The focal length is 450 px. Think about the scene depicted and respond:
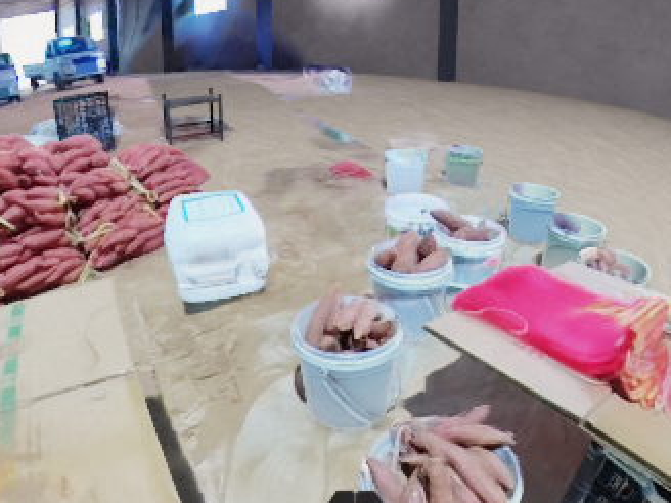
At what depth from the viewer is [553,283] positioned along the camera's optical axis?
2.462 ft

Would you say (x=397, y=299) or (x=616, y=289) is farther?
(x=397, y=299)

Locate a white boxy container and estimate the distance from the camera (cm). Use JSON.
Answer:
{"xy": [207, 232], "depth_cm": 119.1}

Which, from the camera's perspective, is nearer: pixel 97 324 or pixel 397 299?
pixel 97 324

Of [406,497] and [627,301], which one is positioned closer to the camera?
[406,497]

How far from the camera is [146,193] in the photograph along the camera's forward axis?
5.416 ft

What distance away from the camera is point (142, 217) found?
5.108 ft

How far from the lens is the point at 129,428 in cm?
45.3

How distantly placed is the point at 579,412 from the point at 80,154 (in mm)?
1770

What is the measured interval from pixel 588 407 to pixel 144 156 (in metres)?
1.791

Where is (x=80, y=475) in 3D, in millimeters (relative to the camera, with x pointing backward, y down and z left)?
(-383, 232, 267)

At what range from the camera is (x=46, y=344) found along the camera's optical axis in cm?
57.1

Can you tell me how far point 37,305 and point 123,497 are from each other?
1.477ft

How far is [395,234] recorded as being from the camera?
1.383 meters

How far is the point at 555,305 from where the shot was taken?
68.8 centimetres

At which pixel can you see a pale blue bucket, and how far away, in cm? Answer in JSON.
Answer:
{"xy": [352, 379], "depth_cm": 78.2}

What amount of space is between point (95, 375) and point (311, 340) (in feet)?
1.312

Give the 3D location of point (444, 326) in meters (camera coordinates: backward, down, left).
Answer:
(-0.695, 0.118, -0.172)

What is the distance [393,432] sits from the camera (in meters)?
0.599
